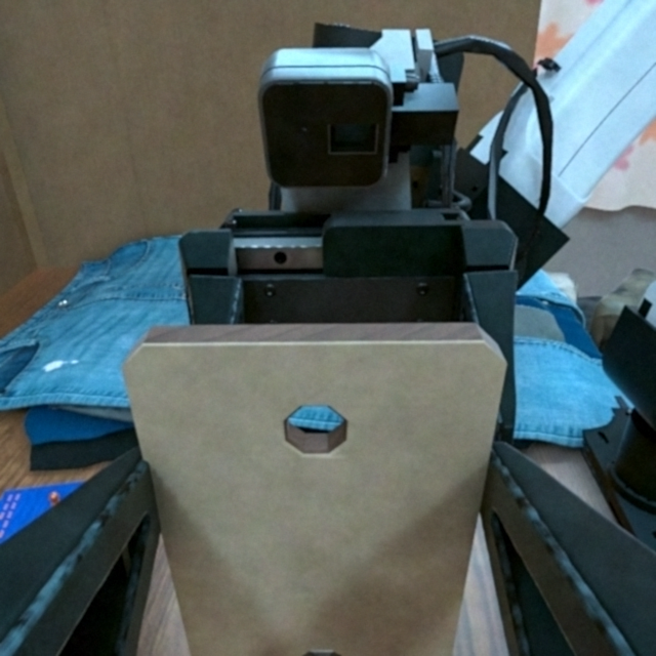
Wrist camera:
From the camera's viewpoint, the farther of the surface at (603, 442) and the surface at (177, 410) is the surface at (603, 442).
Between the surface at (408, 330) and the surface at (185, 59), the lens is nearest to the surface at (408, 330).
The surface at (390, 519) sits four inches from the camera.
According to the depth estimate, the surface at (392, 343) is three inches from the camera.
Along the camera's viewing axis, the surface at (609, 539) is three inches out.
